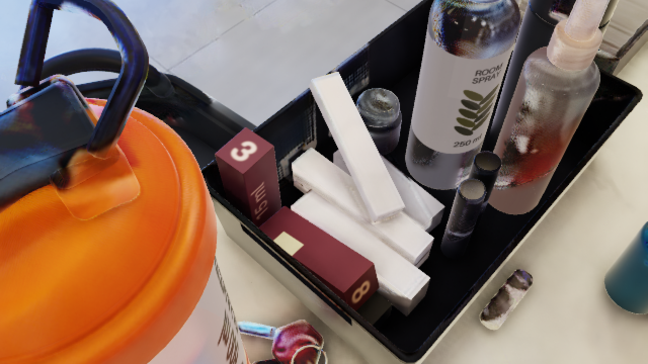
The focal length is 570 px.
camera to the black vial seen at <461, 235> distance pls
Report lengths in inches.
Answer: 13.1
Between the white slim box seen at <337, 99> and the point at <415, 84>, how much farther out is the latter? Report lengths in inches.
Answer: 3.4
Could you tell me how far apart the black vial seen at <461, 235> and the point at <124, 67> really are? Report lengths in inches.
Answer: 9.8
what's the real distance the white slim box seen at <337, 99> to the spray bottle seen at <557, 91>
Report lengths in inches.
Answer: 5.1
